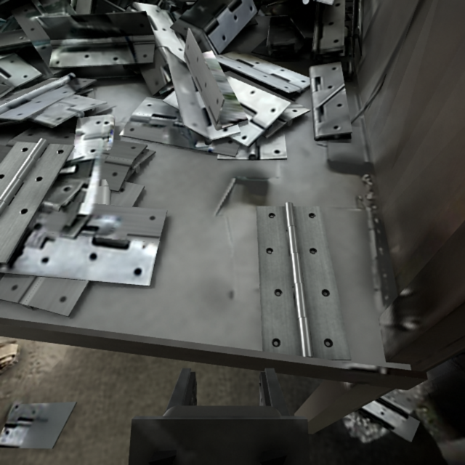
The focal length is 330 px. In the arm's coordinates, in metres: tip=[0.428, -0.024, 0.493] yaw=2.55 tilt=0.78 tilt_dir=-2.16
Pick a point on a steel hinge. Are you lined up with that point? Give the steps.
Steel hinge: pixel (120, 48)
Going straight down, the gripper lands at: (233, 460)
Gap right in the picture ≈ -0.132 m
Gap up in the picture ≈ 0.385 m
Picture right, in the arm's axes = (cos(yaw), sin(yaw)) = (cos(2.55), sin(2.55)) = (-0.830, 0.558)
Picture up, in the arm's axes = (-sin(yaw), cos(yaw)) = (-0.558, -0.830)
Move = gap right * picture right + gap up * picture up = -0.132 * (-0.830, 0.558) + 0.385 * (-0.558, -0.830) = (-0.105, -0.393) m
Target = tip + move = (0.428, -0.024) + (-0.105, -0.393) = (0.323, -0.417) m
Distance to move = sqrt((-0.105)^2 + (-0.393)^2) = 0.407 m
Lined up (within 0.02 m)? 0.407 >= 0.02, so no
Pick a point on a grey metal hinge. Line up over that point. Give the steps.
Grey metal hinge: pixel (303, 336)
Going straight down, the gripper lands at: (233, 460)
Gap right in the picture ≈ 0.047 m
Gap up in the picture ≈ 0.045 m
Picture right, in the arm's axes = (cos(yaw), sin(yaw)) = (cos(2.55), sin(2.55)) = (-0.830, 0.558)
Picture up, in the arm's axes = (-sin(yaw), cos(yaw)) = (-0.558, -0.830)
Move = gap right * picture right + gap up * picture up = 0.047 * (-0.830, 0.558) + 0.045 * (-0.558, -0.830) = (-0.064, -0.011) m
Target = tip + move = (0.428, -0.024) + (-0.064, -0.011) = (0.364, -0.035) m
Distance to move = sqrt((-0.064)^2 + (-0.011)^2) = 0.065 m
Lined up before moving (within 0.02 m)? 0.065 >= 0.02, so no
